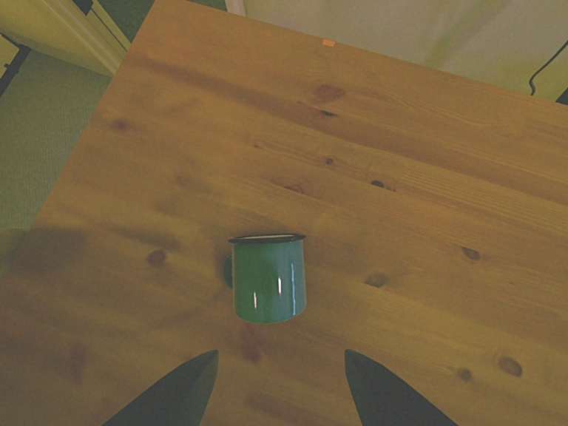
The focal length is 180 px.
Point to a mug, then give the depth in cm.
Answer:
[265,290], 16.1 cm

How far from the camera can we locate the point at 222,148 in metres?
0.27

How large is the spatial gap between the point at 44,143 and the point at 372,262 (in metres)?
1.85

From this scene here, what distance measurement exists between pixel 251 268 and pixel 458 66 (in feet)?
2.61

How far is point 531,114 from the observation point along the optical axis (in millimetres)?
277

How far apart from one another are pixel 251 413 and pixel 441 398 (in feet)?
0.78

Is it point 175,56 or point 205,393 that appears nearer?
point 205,393

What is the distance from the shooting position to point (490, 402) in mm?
219

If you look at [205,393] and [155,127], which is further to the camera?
[155,127]

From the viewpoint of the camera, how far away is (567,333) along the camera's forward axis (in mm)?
230

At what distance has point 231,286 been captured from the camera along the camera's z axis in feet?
0.74

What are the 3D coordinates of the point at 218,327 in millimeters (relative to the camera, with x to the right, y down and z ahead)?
(-87, 152, 233)

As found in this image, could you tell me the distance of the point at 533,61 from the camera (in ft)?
1.48

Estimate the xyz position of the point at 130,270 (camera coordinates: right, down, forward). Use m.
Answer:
(-0.214, 0.080, 0.245)

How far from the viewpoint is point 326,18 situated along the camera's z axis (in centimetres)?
50.3

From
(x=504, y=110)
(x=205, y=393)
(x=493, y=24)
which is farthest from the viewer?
(x=493, y=24)

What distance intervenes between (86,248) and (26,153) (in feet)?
5.15

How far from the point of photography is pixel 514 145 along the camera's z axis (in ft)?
0.89
